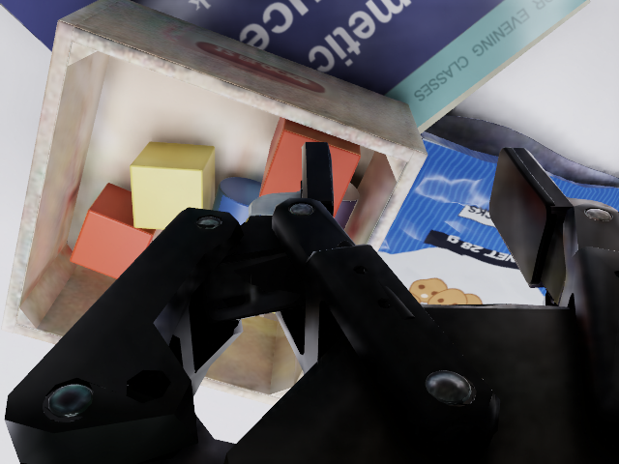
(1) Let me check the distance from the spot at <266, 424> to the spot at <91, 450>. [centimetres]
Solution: 2.2 cm.
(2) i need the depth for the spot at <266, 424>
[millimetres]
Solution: 79 mm.
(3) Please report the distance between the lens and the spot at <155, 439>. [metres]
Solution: 0.078 m.
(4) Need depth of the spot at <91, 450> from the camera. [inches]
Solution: 3.0 in.
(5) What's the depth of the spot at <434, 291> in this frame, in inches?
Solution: 13.2 in.
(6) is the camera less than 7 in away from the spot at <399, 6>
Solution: No.
